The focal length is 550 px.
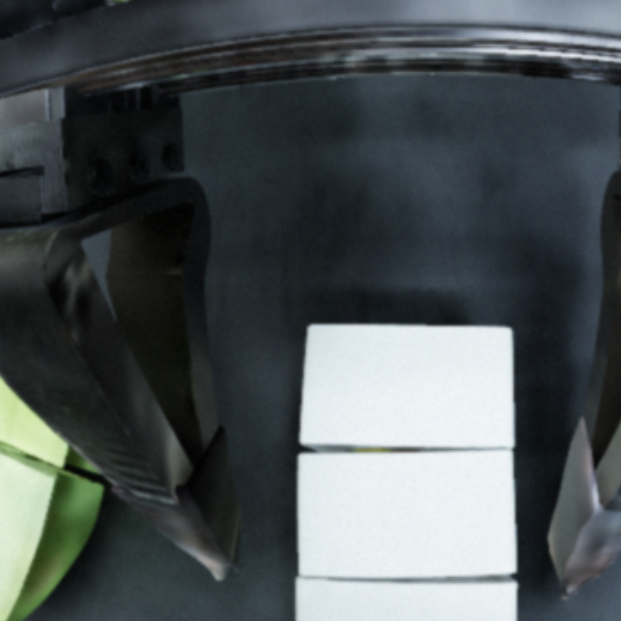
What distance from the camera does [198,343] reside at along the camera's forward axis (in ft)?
0.347

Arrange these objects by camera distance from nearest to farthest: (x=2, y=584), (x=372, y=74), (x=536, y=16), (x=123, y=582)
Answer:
(x=536, y=16), (x=372, y=74), (x=2, y=584), (x=123, y=582)

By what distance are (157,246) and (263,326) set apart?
0.047 metres

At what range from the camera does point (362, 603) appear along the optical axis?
0.267 ft

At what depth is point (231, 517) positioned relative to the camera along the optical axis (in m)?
0.108

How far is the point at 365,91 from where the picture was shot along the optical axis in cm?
16.5

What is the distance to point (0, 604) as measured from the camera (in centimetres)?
10.6

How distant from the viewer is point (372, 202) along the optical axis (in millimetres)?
150

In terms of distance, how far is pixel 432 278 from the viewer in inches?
5.45

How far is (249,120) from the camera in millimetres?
170

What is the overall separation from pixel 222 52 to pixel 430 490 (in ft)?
0.235

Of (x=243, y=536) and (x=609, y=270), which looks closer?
(x=609, y=270)

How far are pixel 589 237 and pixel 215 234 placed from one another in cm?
10.4

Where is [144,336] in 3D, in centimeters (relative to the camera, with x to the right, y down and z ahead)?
(-3.2, 0.5, 10.3)

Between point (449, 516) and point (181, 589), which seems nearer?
point (449, 516)

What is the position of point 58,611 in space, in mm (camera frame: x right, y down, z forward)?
(-75, 80, 130)

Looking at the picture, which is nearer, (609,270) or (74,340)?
(74,340)

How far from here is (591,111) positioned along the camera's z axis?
0.147 metres

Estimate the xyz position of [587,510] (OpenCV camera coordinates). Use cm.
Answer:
(4.5, 3.4, 7.9)

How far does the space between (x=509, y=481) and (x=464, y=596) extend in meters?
0.021

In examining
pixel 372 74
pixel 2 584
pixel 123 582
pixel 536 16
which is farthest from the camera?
pixel 123 582

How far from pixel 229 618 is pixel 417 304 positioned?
0.092 m

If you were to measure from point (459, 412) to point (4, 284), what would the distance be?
2.84 inches
